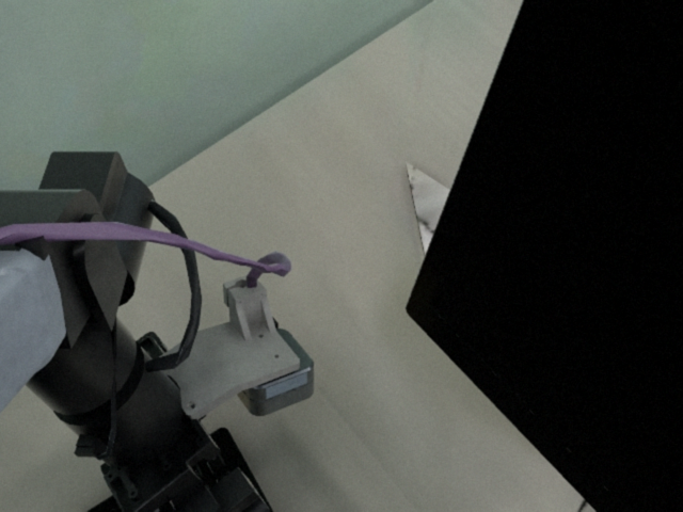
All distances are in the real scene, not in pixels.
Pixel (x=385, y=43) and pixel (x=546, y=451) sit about 41 cm from each other.
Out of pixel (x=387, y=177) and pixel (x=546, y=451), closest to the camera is pixel (x=546, y=451).
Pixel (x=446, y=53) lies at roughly 86 cm from the camera.
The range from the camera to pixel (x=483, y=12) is 88 cm.
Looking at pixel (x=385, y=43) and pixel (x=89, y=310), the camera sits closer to pixel (x=89, y=310).
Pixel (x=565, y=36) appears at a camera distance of 47 cm.
